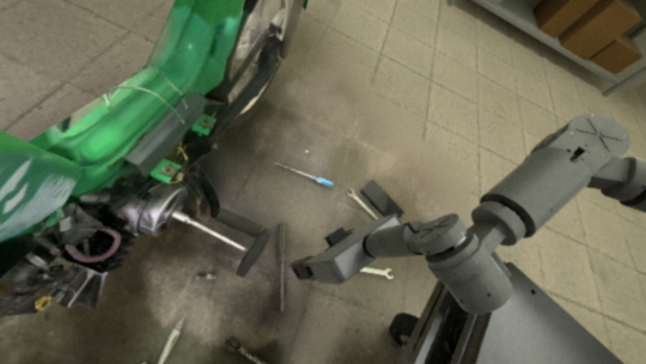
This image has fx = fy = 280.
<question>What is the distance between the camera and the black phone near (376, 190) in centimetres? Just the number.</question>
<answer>99</answer>
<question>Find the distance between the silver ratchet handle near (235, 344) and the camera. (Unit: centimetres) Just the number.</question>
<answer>63</answer>
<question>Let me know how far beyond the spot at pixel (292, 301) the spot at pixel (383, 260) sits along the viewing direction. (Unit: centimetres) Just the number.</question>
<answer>15</answer>
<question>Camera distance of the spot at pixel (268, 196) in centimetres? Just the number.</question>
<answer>85</answer>
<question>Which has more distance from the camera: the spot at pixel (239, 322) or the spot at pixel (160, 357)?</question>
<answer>spot at pixel (239, 322)</answer>
